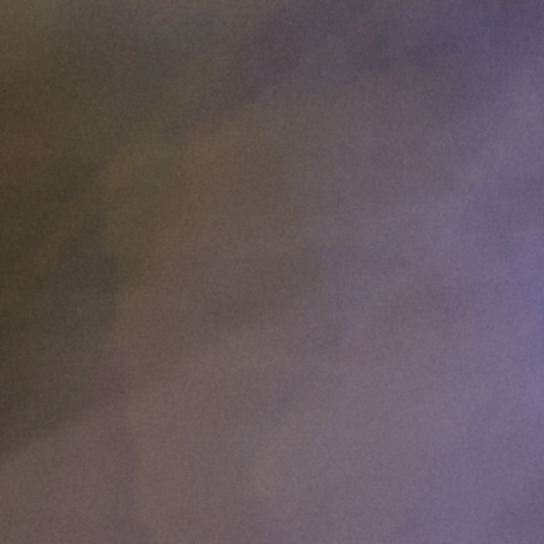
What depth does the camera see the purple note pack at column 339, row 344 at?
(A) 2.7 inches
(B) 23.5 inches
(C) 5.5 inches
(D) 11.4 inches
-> A
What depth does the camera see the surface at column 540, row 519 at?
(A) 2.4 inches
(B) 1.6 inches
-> A
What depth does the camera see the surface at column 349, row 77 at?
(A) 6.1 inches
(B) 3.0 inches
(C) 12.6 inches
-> B
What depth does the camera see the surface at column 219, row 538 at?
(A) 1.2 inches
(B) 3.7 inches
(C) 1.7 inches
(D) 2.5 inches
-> D
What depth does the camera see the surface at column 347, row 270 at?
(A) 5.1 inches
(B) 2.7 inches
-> B
